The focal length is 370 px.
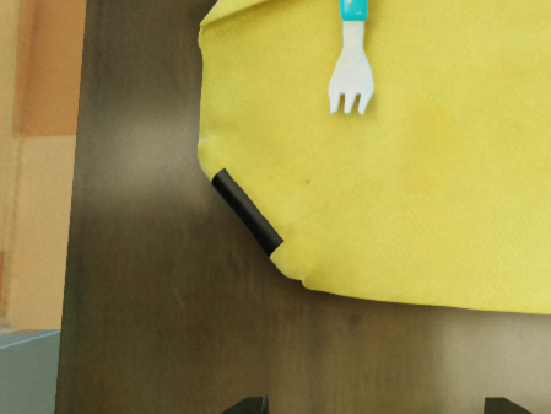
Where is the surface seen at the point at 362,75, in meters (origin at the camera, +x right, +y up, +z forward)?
(0.046, 0.066, 0.179)

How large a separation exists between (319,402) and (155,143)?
0.16m

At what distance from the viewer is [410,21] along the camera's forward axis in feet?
0.56

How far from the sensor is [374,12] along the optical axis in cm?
18.0

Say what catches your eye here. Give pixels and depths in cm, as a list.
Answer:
- fork (355, 59): 18.0 cm

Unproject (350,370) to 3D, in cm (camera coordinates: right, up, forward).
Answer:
(4.0, -7.7, 17.9)

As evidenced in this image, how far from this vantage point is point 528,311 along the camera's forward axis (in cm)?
14.1

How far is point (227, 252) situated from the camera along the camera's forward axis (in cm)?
21.0

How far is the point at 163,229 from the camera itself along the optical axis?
0.23 metres

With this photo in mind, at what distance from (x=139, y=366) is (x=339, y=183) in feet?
0.45

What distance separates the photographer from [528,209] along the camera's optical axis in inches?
5.63

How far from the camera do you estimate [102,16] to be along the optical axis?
251 millimetres

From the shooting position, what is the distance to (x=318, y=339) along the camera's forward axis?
0.19 m

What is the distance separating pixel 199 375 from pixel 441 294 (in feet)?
0.41

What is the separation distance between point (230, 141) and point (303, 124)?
0.121ft
